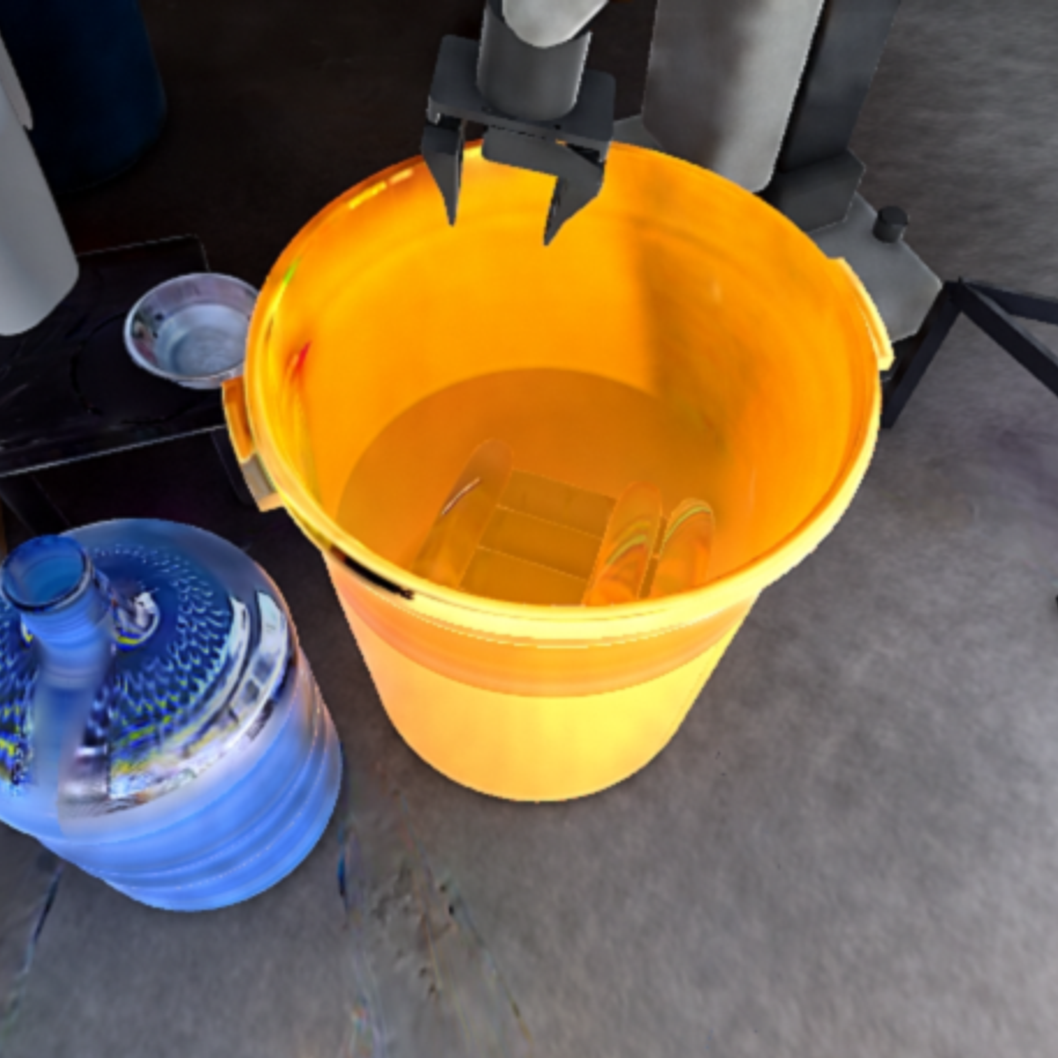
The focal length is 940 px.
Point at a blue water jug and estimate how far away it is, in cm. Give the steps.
Position in the image: (209, 785)
Edge pixels: (57, 853), (242, 553)
Size in the image = √((242 − 57)² + (853 − 553)²) = 352 px
Physical size ≈ 26.3 cm
Distance = focal length × physical size / size in the image = 940 × 26.3 / 352 = 70.2 cm
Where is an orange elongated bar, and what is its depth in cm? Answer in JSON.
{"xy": [640, 501], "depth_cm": 97.2}
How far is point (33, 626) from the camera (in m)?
0.616
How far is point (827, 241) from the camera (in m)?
1.200
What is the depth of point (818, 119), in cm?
107.9
